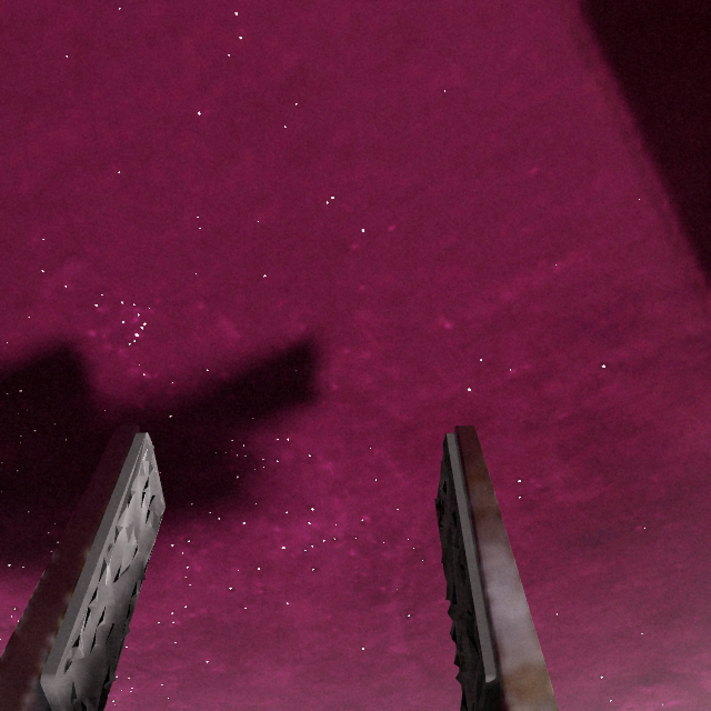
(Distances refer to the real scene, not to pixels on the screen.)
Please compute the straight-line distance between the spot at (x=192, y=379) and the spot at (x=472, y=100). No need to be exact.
roughly 11cm
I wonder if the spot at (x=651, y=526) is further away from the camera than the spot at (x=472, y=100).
yes
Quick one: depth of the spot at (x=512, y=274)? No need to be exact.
The camera is 18cm from the spot at (x=512, y=274).
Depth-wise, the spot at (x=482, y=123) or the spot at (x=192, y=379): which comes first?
Looks like the spot at (x=482, y=123).
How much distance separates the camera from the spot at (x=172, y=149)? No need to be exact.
Roughly 16cm.
